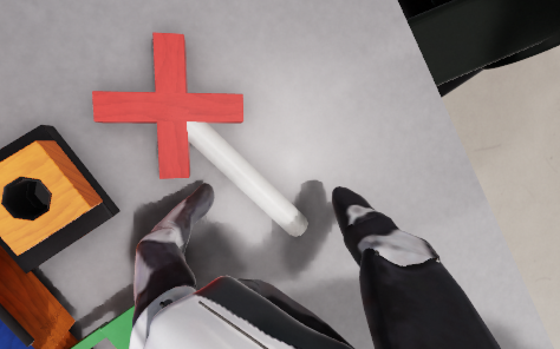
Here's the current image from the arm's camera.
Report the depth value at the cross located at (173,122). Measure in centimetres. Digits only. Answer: 14.9
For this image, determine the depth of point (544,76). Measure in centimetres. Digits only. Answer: 110.5
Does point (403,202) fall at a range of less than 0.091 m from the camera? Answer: no
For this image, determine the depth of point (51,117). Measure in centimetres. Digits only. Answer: 15.0
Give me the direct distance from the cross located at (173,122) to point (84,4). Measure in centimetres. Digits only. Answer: 6.5
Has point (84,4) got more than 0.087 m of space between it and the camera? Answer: yes
